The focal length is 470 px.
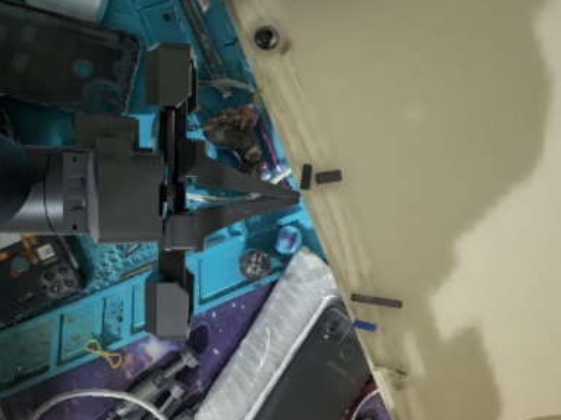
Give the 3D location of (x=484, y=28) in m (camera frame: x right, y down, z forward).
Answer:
(0.118, -0.105, 0.265)

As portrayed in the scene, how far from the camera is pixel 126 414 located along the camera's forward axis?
0.408 metres

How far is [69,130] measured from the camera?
0.413 metres

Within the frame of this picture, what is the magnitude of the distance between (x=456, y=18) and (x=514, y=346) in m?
0.189

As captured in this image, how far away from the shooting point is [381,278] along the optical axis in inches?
9.69

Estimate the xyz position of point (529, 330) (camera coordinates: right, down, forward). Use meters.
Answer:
(0.142, 0.068, 0.258)

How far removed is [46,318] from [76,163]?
172 mm

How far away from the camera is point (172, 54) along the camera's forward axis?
29.0 centimetres

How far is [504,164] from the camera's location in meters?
0.262

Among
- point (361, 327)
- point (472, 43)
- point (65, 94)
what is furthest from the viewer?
point (65, 94)

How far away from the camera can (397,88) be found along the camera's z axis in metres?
0.255

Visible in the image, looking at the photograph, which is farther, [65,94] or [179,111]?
[65,94]

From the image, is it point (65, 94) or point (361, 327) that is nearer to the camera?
point (361, 327)

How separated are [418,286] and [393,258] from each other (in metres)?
0.021

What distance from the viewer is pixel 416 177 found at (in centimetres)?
25.3

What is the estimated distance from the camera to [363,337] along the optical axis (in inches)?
9.60

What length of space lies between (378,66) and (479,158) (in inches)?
3.03
